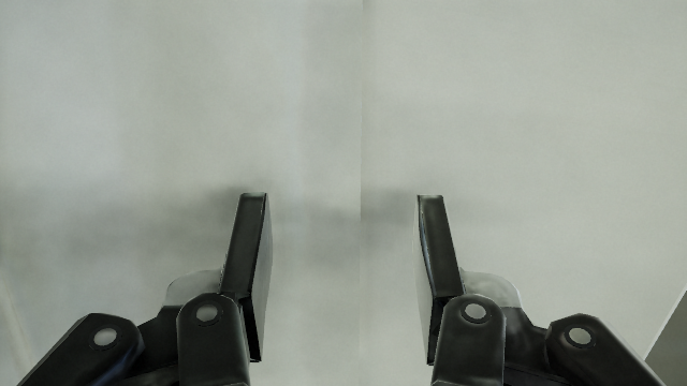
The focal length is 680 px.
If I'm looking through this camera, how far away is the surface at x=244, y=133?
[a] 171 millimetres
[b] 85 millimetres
a
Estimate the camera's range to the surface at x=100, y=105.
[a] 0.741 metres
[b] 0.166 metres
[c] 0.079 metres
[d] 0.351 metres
b
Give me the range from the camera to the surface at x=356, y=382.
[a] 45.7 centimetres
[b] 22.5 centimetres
b
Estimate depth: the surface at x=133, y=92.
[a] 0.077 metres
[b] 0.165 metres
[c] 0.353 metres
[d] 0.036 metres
b
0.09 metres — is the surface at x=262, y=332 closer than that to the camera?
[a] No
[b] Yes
a
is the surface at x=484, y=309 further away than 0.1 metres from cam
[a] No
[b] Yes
b
